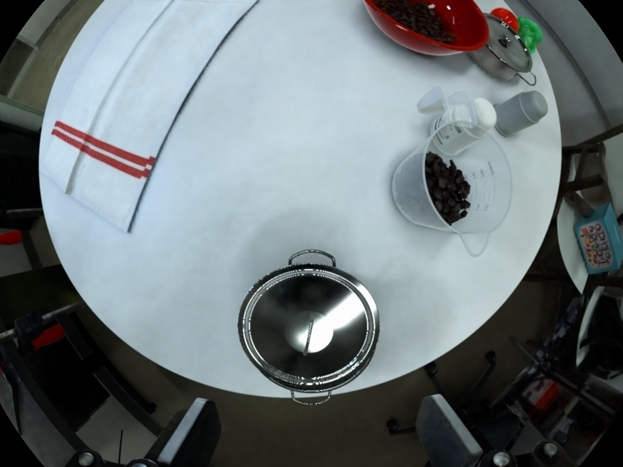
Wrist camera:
The actual distance between the teal box at [585, 229] and the spot at [215, 310] is close to 1.21 metres.
The photo places the white towel at [131, 55] at a depth of 0.21 metres.
A string stretched from the white towel at [131, 55] to the grey container at [525, 112] would measure 0.49 metres.
